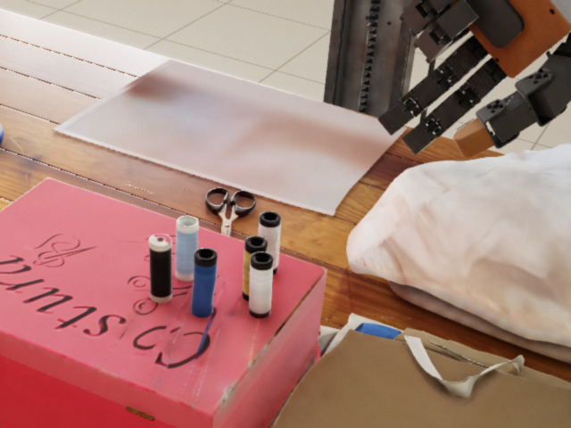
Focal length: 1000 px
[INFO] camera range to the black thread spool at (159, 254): 80 cm.
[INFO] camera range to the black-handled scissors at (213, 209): 114 cm.
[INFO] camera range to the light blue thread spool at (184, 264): 84 cm.
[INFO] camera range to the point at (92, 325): 79 cm.
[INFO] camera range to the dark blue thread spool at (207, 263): 78 cm.
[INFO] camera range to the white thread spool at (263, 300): 80 cm.
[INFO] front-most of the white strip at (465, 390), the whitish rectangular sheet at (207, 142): The white strip.
